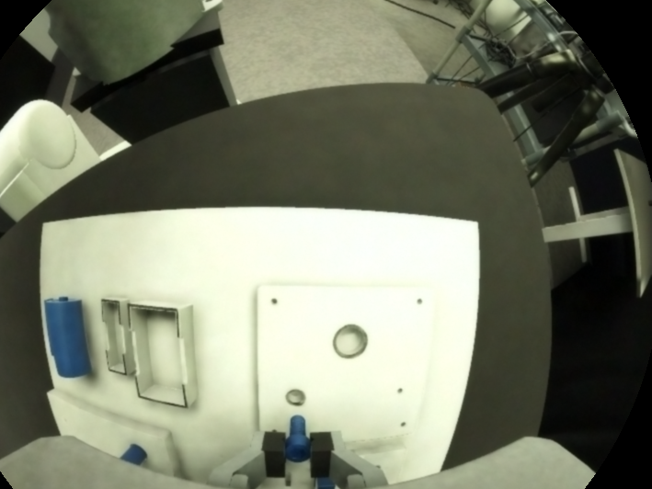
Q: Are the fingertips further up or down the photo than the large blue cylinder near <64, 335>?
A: down
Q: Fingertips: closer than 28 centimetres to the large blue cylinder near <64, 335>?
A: yes
